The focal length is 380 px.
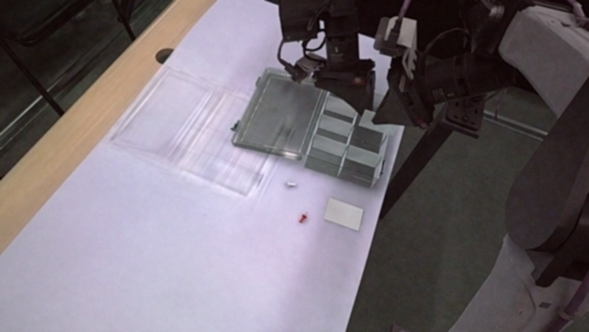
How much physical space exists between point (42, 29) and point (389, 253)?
4.119 ft

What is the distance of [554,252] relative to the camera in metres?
0.248

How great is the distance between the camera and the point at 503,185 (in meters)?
1.477

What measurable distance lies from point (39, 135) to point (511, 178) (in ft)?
5.857

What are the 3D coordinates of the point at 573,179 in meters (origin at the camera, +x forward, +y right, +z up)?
(0.230, 0.170, -0.008)

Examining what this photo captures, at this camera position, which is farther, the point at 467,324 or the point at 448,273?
the point at 448,273

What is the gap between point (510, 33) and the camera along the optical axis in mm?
383

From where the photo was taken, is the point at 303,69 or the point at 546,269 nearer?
the point at 546,269

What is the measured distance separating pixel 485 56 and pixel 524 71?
116 millimetres

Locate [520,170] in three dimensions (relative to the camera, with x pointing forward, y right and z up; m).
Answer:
(1.524, 0.912, -0.017)

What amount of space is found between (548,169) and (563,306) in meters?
0.105

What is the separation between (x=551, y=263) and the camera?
0.821 feet

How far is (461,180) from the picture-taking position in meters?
1.467

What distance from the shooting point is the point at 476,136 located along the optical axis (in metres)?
0.758

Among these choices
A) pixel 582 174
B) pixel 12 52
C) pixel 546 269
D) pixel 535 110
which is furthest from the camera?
pixel 535 110

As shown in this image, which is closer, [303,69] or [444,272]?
[303,69]

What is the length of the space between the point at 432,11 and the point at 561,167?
1499 mm

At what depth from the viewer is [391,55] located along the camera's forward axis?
48.4 centimetres

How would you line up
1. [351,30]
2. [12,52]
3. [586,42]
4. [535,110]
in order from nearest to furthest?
1. [586,42]
2. [351,30]
3. [12,52]
4. [535,110]

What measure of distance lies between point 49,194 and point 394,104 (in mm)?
567

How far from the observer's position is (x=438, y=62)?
1.673 ft

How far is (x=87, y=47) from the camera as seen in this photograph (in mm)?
1588

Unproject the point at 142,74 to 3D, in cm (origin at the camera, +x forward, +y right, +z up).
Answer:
(76.9, -31.0, 18.7)
